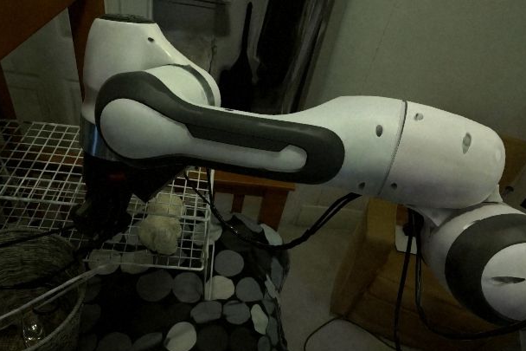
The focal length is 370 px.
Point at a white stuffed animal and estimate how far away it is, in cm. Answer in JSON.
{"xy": [159, 233], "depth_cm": 85.7}
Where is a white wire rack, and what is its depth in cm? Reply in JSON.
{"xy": [131, 263], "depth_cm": 87.4}
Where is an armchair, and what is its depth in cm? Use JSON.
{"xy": [366, 314], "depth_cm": 180.6}
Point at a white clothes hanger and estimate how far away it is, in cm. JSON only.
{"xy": [99, 269], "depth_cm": 62.0}
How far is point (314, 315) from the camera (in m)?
1.94
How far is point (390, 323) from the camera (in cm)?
177.8
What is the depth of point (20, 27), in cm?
55.8
